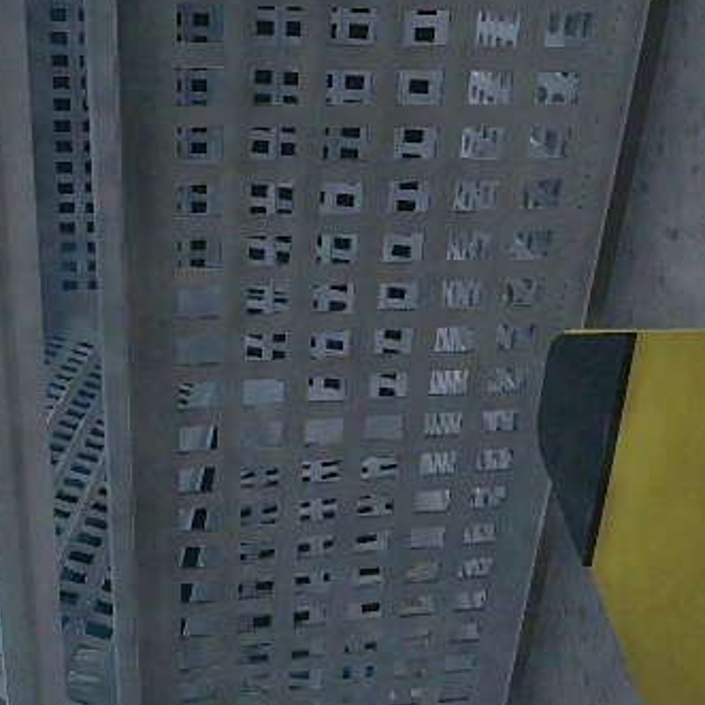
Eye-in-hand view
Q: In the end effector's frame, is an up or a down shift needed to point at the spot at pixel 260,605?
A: For pointing at the spot at pixel 260,605, the required vertical shift in the tool frame is down.
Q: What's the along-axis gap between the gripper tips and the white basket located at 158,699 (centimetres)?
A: Along the gripper's pointing direction, the white basket located at 158,699 lies ahead of the fingertips by 7.7cm.
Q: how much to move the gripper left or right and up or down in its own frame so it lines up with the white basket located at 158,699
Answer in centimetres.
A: To center the white basket located at 158,699 on the tool axis, the gripper moves 1.9cm left and 12.2cm down.
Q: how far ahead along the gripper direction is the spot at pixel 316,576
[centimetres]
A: Projected onto the approach axis, the distance from the fingertips to the spot at pixel 316,576 comes to 19.0cm.
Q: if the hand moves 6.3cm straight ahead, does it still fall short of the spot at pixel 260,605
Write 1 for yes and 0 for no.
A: 1
